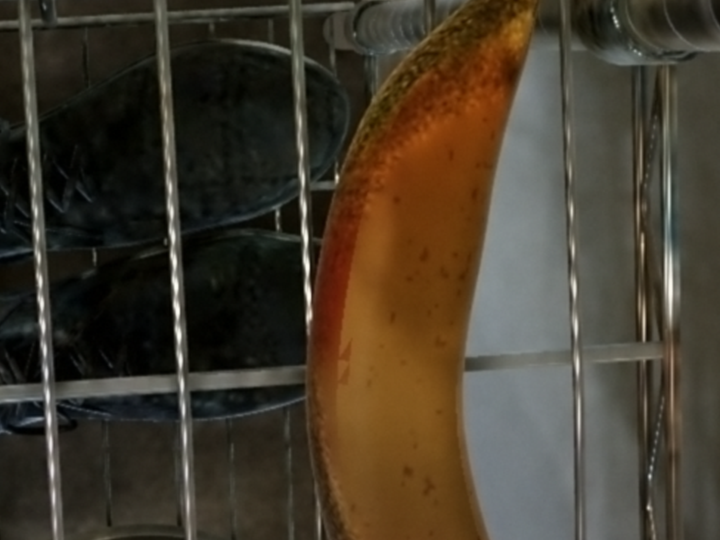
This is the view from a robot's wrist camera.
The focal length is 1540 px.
Check if the banana @ (394, 317) is closer to camera than the point at (273, 416). Yes or no?
Yes
At what distance from the camera does the point at (161, 59) appear in centimetres? Roughly is fine. Use a full sentence.
The camera is separated from the point at (161, 59) by 34 cm.
Compare the depth of the point at (196, 474) and the point at (214, 129). Which is farther? Use a full sentence.
Looking at the point at (196, 474) and the point at (214, 129), the one further back is the point at (196, 474).
